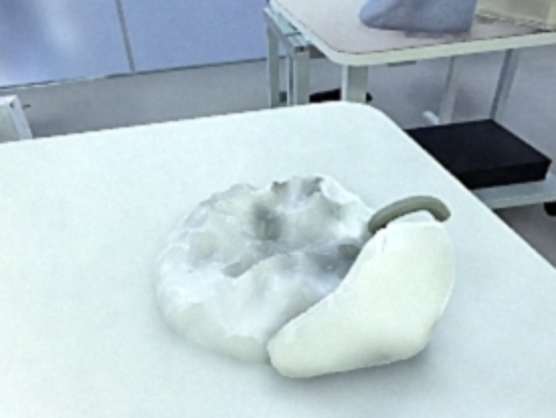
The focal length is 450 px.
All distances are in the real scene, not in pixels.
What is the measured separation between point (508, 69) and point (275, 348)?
2.098 metres

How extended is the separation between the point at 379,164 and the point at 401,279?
0.250 metres

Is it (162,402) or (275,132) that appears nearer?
(162,402)

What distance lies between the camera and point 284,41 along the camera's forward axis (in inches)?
55.64

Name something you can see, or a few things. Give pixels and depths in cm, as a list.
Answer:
- white bag [314,261]: 29.4 cm

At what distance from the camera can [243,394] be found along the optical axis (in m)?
0.244

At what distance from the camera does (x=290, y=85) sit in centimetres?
223.3

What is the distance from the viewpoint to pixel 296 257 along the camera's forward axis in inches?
11.31

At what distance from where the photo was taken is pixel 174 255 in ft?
1.047

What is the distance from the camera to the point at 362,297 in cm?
22.5

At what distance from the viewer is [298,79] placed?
1330mm

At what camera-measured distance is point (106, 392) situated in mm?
244

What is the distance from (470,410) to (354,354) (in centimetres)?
6.3

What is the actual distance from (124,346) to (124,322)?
0.021 m

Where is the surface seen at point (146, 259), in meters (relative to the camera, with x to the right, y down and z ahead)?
(-0.106, 0.041, 0.341)

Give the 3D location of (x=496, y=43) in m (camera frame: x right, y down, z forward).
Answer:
(0.327, -0.252, 0.744)
